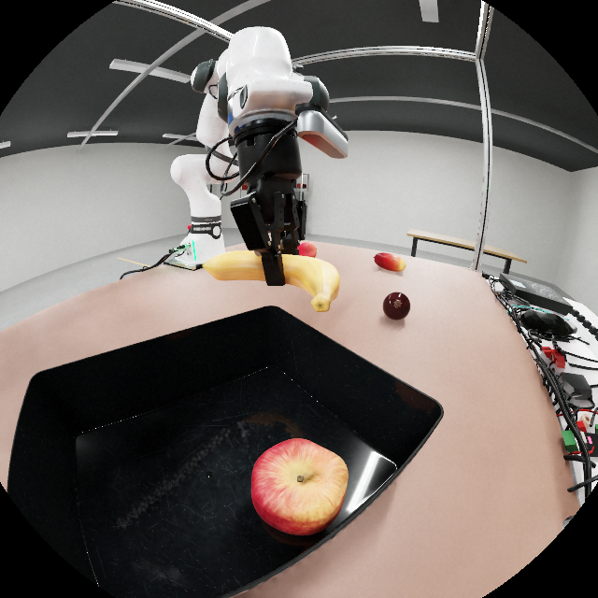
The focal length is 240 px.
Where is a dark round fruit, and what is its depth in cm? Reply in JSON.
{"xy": [393, 311], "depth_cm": 45.5}
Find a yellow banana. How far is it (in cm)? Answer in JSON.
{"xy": [308, 274], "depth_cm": 24.3}
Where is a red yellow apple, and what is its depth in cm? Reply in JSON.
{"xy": [312, 479], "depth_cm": 12.9}
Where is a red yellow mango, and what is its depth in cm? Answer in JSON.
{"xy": [395, 261], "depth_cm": 79.8}
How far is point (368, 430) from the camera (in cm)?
21.7
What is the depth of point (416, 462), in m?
0.19
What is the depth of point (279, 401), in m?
0.28
